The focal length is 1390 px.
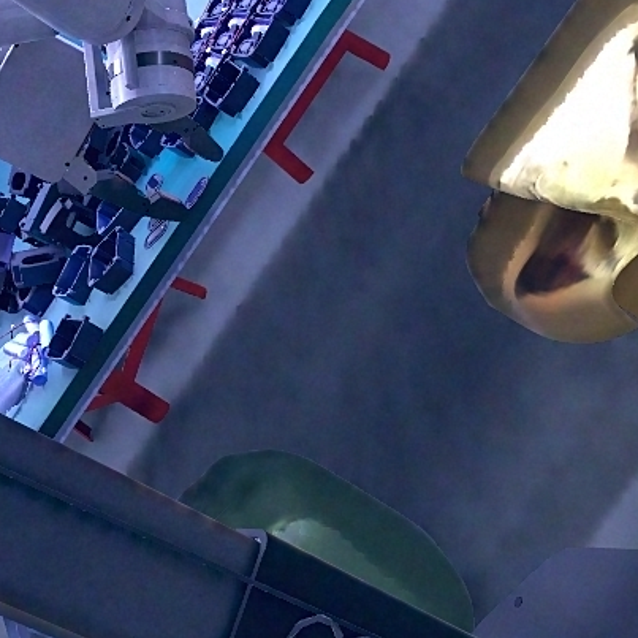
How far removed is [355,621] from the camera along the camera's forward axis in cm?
118.6

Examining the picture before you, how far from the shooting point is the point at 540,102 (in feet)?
6.026

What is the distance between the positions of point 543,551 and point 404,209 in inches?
38.04

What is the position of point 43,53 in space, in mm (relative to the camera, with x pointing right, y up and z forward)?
(-311, 300, 1550)

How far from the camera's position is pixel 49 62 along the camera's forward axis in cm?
155.7

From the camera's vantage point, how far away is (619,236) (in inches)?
65.95

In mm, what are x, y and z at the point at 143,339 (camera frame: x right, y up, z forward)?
(-408, -47, 3226)

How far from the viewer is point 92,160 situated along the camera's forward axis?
192.7 cm

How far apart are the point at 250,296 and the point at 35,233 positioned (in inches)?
50.44

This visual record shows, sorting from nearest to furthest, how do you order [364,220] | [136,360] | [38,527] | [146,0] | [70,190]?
[38,527] < [146,0] < [70,190] < [364,220] < [136,360]

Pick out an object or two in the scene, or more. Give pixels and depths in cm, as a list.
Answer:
- dark blue housing [83,333]: 173.8 cm
- piled housing [64,235]: 188.8 cm

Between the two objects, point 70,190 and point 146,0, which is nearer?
point 146,0

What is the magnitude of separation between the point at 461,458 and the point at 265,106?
0.817 metres

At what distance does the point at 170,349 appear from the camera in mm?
3362

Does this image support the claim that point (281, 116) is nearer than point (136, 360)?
Yes

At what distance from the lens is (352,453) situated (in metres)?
2.551

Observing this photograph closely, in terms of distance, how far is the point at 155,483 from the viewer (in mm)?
3089

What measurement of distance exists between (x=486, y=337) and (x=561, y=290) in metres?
0.675
